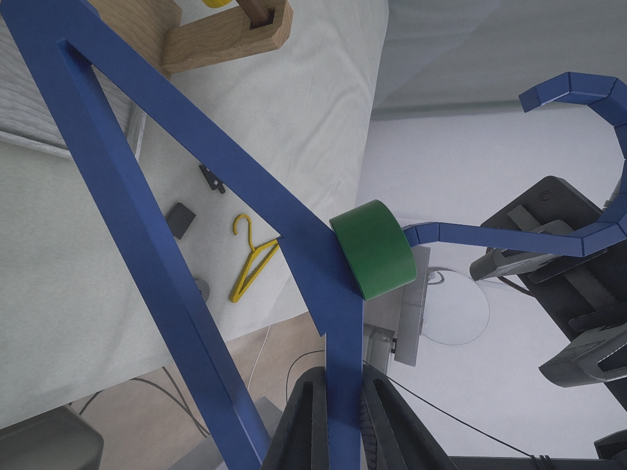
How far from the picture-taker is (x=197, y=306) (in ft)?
0.217

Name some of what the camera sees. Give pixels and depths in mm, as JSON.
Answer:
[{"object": "blue hanger", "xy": [44, 10], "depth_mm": 55}, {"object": "round green bead", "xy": [382, 260], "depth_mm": 54}, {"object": "yellow hanger", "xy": [234, 299], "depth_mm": 449}]

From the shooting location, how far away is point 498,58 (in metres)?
1.281

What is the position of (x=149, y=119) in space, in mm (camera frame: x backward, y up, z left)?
(-289, 140, 197)

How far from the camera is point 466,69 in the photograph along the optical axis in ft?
4.518

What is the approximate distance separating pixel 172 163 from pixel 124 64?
0.306 meters

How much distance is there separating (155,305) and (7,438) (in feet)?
1.689

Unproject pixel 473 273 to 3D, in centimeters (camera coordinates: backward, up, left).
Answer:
(-9.7, -1.5, -6.5)

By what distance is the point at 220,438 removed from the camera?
2.54 inches

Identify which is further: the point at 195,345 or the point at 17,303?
the point at 17,303

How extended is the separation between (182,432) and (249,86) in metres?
1.181

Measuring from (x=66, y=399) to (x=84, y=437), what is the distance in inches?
9.34

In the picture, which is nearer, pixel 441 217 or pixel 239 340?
pixel 239 340

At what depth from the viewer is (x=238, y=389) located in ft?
0.225

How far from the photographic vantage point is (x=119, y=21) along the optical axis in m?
0.218

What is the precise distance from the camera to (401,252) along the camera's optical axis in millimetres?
54

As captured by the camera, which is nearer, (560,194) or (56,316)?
(560,194)

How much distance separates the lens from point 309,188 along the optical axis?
0.670 meters
